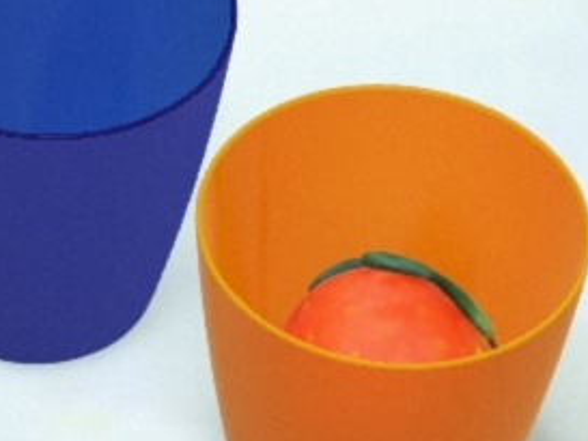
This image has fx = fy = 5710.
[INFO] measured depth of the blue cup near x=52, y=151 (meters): 1.12
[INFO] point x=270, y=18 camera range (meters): 1.27
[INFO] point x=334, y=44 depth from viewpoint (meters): 1.26
